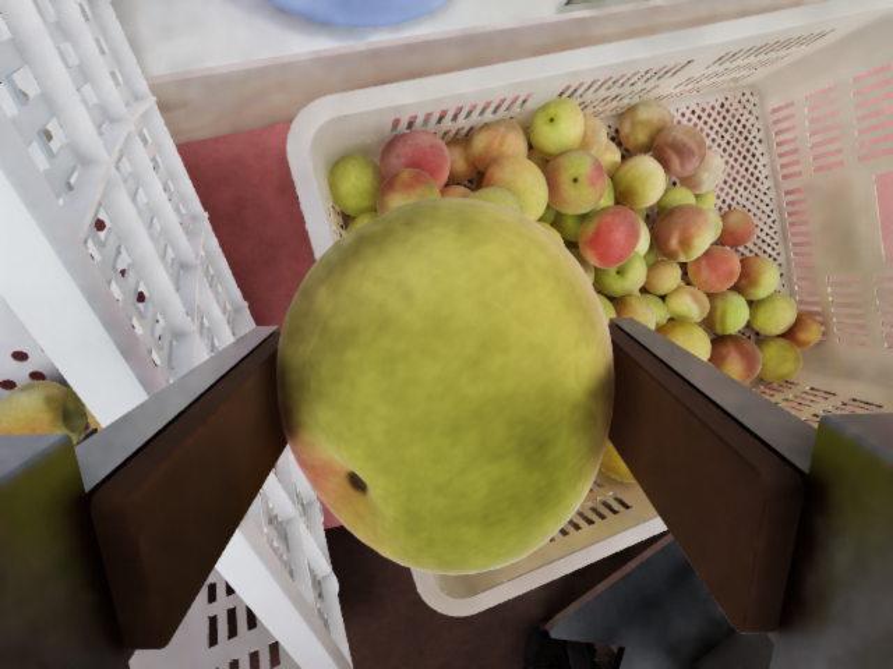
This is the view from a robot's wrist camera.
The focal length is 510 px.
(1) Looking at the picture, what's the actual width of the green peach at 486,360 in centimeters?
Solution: 4.4
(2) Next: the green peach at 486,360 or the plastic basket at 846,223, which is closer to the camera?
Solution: green peach
